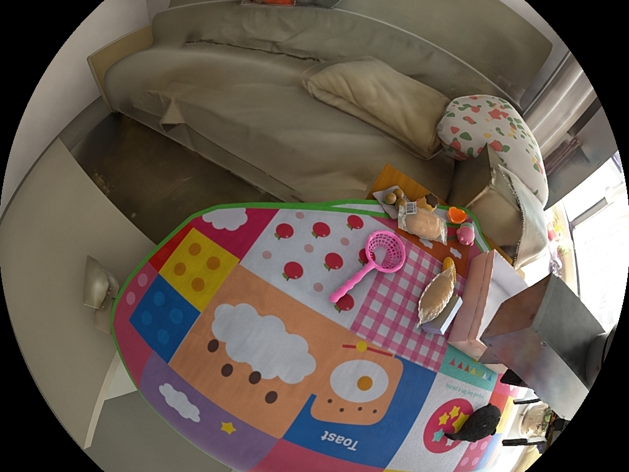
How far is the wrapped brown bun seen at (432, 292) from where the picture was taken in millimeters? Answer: 297
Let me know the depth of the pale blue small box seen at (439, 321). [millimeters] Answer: 285
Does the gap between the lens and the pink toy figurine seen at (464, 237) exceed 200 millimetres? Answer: yes
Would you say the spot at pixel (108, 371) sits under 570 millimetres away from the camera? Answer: yes
